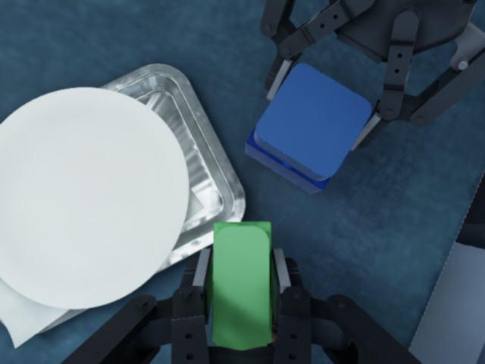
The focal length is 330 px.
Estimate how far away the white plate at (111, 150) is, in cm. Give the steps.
Physical size ~ 20.7 cm
Edge pixels: (94, 87), (94, 307)
Size in the image = 307 - 87 = 220 px
Distance = focal length * physical size / size in the image = 330 * 20.7 / 220 = 31.1 cm
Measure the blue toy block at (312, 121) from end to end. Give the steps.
Physical size ~ 7.8 cm
Edge pixels: (280, 174), (337, 81)
Size in the image = sqrt((337 - 280)**2 + (174 - 81)**2) = 109 px
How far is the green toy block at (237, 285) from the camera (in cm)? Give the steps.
Physical size ~ 2.8 cm
Edge pixels: (213, 285), (271, 285)
Size in the image = 271 - 213 = 58 px
Distance = focal length * physical size / size in the image = 330 * 2.8 / 58 = 15.9 cm
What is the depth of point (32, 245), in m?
0.318
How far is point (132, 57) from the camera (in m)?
0.353
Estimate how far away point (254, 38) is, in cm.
35.6
